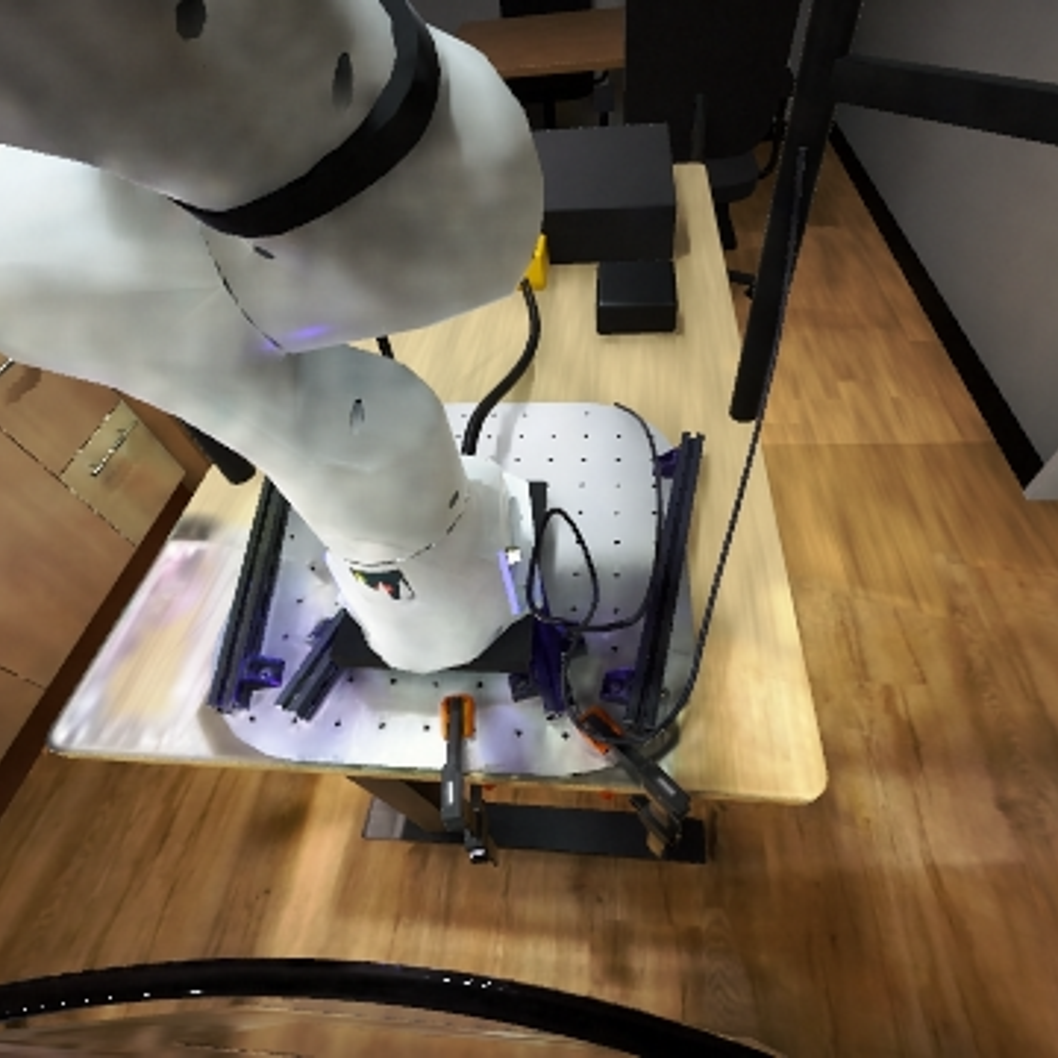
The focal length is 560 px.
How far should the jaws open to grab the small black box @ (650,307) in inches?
4.4 inches.
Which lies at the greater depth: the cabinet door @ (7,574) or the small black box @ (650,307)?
The cabinet door.
